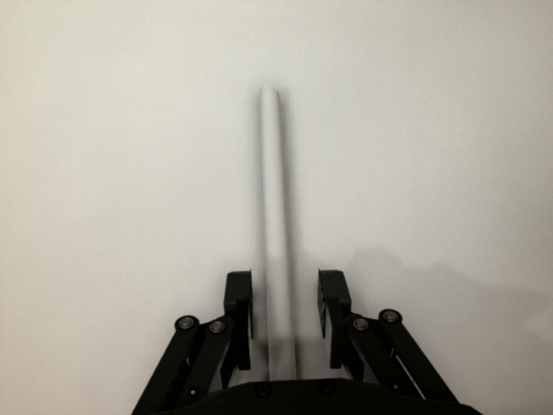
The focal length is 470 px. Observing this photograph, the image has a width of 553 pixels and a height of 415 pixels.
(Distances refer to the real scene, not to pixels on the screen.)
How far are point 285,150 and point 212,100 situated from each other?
0.045 m

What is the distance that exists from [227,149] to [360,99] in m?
0.071

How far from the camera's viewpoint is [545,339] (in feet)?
0.594

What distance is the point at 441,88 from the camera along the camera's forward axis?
9.24 inches

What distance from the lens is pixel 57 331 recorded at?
178 millimetres

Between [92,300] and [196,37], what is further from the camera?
[196,37]

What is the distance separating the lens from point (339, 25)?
252mm

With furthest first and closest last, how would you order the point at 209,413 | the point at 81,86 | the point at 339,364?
the point at 81,86 > the point at 339,364 > the point at 209,413

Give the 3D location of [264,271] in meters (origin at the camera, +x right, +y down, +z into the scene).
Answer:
(-0.005, 0.026, 0.190)

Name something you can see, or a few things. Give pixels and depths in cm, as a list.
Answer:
- white straw (277, 222): 19.0 cm

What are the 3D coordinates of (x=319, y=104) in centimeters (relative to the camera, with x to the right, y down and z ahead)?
(2.1, -5.0, 22.8)

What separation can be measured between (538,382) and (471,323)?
0.100 feet

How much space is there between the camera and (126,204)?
0.202 m

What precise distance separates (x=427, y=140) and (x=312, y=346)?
11.1 centimetres

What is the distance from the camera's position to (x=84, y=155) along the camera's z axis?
21.2 cm

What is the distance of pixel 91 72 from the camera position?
0.233 meters

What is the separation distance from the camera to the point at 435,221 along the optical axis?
20.2 cm

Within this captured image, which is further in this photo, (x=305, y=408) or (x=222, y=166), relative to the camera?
(x=222, y=166)
